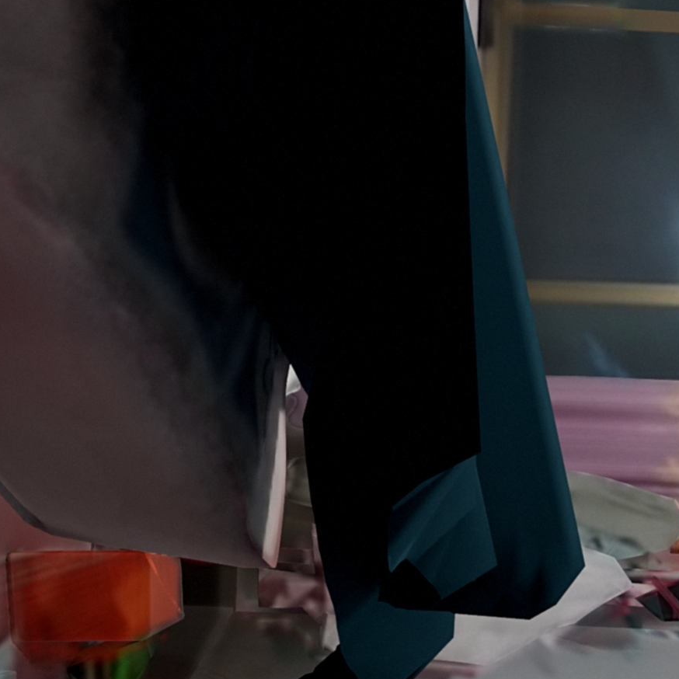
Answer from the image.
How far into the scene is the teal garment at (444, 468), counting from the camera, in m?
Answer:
The teal garment at (444, 468) sits about 0.147 m away.
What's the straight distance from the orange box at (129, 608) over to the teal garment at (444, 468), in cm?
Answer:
It comes to 169.7 cm.
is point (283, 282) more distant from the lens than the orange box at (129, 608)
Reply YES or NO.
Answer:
NO
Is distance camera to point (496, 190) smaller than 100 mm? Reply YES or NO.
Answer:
NO
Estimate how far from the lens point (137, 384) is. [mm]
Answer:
The depth is 244 mm.
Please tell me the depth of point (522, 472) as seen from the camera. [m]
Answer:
It's roughly 0.252 m from the lens.
